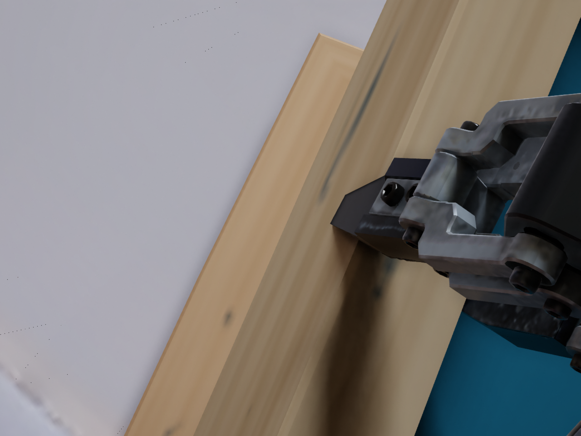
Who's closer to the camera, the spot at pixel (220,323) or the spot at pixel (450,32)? The spot at pixel (450,32).
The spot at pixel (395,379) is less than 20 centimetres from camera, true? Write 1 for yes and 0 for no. 0
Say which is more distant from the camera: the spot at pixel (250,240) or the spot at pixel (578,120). The spot at pixel (250,240).
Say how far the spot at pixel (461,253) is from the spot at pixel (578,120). Approx. 3.5 centimetres.
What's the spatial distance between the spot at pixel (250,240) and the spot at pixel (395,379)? Approx. 25.1 centimetres.
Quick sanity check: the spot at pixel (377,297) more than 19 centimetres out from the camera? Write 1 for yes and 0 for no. 1
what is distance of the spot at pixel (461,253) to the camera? Approx. 28.1 centimetres.
